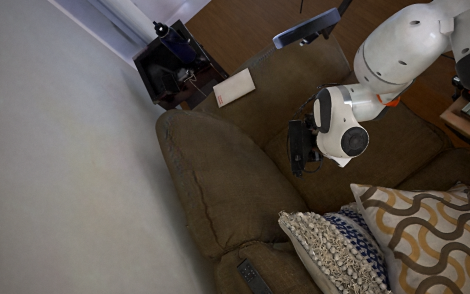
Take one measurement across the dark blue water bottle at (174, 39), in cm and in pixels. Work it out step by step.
Physical span ≈ 29.1 cm
Edges: (154, 20), (194, 58)
Span in pixels = √((194 - 154)² + (58 - 20)²) = 55 px
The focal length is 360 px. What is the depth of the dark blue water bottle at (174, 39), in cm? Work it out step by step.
Distance = focal length × physical span / span in pixels = 360 × 29.1 / 55 = 190.5 cm
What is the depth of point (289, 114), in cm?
169.6
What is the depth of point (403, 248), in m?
0.980
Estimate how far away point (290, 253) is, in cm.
122.7
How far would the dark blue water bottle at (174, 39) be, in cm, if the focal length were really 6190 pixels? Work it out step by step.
Distance = focal length × physical span / span in pixels = 6190 × 29.1 / 55 = 3275.1 cm
